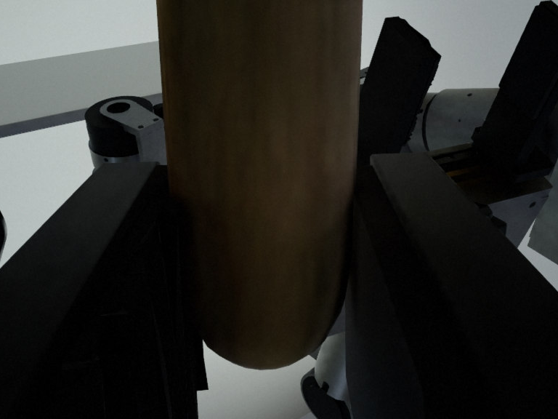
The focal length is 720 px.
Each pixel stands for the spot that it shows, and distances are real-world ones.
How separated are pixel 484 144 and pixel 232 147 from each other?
13.18 inches

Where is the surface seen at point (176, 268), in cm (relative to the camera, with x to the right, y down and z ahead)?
(-0.9, 0.5, 6.6)

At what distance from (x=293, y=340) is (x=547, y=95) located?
0.293 metres

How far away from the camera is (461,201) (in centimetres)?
6.4

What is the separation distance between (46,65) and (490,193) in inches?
69.07

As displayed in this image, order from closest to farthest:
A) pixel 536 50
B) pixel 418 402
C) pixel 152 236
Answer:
pixel 418 402
pixel 152 236
pixel 536 50

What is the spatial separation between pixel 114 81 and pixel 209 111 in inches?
68.08

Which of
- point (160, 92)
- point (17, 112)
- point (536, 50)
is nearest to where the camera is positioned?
point (536, 50)

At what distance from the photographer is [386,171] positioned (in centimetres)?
7.3

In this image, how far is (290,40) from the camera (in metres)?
0.058

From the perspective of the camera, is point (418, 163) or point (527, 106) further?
point (527, 106)

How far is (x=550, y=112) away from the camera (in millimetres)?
339

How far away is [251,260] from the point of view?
6.6cm

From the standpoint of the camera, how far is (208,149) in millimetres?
62

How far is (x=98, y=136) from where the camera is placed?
61.7 centimetres

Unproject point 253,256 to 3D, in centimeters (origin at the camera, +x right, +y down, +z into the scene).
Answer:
(-0.2, 0.4, 6.5)

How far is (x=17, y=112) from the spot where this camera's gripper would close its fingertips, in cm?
151.0

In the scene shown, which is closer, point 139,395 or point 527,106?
point 139,395

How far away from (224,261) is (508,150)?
320mm

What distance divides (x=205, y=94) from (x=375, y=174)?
0.023 m

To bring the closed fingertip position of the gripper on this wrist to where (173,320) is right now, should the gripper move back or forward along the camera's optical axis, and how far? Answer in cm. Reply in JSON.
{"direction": "back", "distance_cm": 1.7}

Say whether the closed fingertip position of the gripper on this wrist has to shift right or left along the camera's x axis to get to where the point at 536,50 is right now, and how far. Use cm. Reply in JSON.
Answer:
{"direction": "right", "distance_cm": 11.9}

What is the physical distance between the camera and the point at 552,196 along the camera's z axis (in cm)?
60.0

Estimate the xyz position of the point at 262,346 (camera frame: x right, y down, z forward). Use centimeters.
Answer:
(-0.2, 1.3, 7.0)

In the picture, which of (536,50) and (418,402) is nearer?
(418,402)

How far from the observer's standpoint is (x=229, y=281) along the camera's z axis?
0.220 feet

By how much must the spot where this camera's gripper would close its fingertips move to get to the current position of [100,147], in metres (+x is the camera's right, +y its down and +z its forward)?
(-0.152, -0.061, 0.540)
